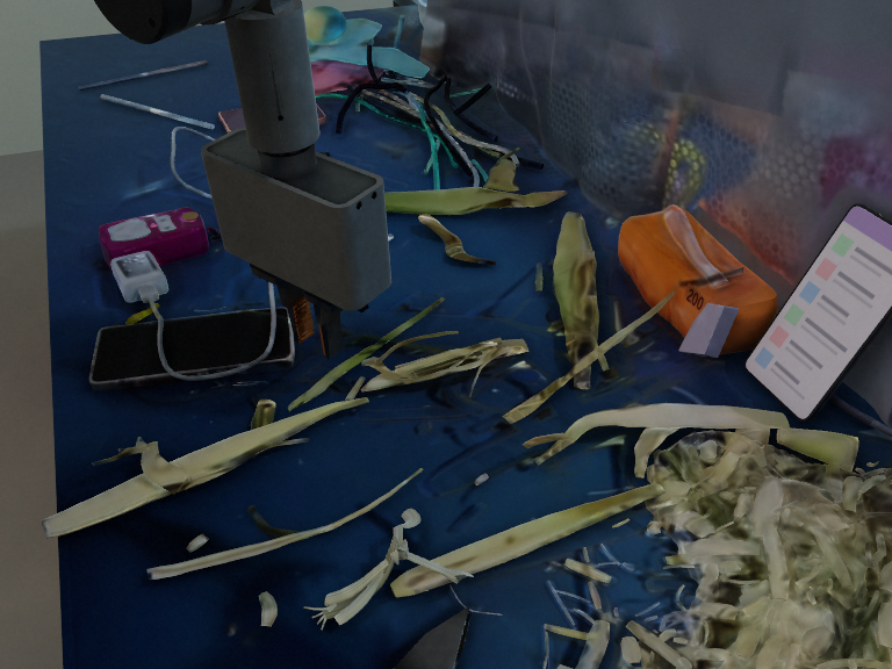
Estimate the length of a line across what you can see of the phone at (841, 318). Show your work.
Physical span ≈ 7.9 cm
Opposite edges: (795, 287), (873, 340)
Span in the image = √((873 - 795)² + (340 - 287)²) = 94 px
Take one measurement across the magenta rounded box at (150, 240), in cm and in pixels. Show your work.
Physical span ≈ 11.4 cm
Opposite edges: (102, 251), (212, 228)
Span in the image = √((212 - 102)² + (251 - 228)²) = 112 px
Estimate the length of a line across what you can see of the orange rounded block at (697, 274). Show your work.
Physical span ≈ 8.4 cm
Opposite edges: (661, 315), (723, 246)
Span in the image = √((723 - 661)² + (315 - 246)²) = 93 px
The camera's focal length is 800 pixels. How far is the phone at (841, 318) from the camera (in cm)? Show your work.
Distance from the camera = focal length · physical span / span in the image = 800 · 7.9 / 94 = 67.2 cm
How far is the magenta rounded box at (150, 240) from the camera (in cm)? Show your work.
Distance from the camera = focal length · physical span / span in the image = 800 · 11.4 / 112 = 81.4 cm
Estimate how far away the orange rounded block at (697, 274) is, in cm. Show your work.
Distance from the camera = focal length · physical span / span in the image = 800 · 8.4 / 93 = 72.3 cm
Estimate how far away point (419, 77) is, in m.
1.173
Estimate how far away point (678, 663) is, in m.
0.476
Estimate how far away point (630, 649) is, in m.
0.484
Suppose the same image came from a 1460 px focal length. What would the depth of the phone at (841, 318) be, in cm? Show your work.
Distance from the camera = focal length · physical span / span in the image = 1460 · 7.9 / 94 = 122.7 cm
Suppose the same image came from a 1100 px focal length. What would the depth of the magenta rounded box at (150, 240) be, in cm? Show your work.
Distance from the camera = focal length · physical span / span in the image = 1100 · 11.4 / 112 = 112.0 cm
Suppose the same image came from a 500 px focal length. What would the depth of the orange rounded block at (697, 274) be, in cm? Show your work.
Distance from the camera = focal length · physical span / span in the image = 500 · 8.4 / 93 = 45.2 cm
